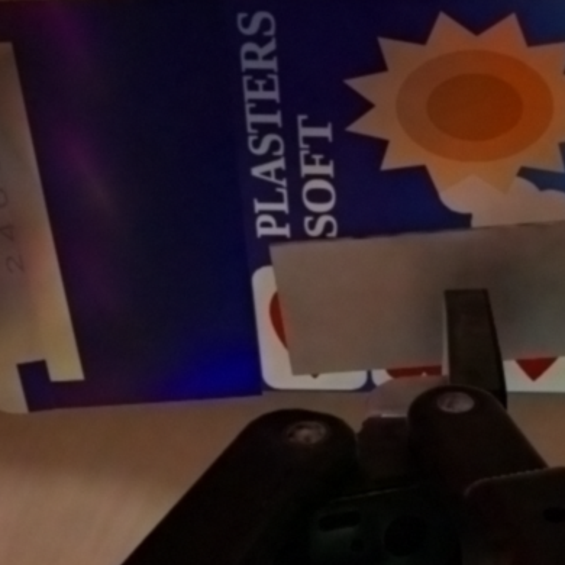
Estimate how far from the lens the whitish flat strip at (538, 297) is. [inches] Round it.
7 in

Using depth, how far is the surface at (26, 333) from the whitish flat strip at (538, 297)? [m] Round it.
0.09 m

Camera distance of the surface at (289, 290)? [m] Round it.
0.18 m

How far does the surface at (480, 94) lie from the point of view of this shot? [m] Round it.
0.16 m

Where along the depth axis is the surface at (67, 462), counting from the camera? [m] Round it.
0.25 m

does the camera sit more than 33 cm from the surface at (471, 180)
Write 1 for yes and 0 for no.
0

